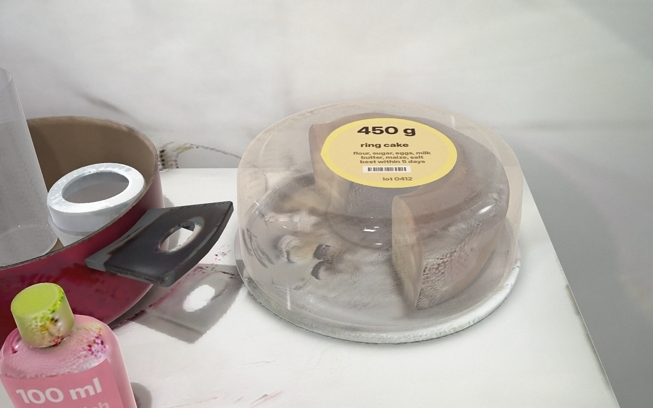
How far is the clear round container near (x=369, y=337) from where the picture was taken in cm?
37.6 cm
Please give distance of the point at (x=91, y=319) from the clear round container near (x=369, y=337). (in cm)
16.3 cm
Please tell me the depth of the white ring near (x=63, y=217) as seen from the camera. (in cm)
39.8 cm
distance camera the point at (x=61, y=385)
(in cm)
27.1 cm
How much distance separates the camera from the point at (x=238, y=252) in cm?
44.1 cm
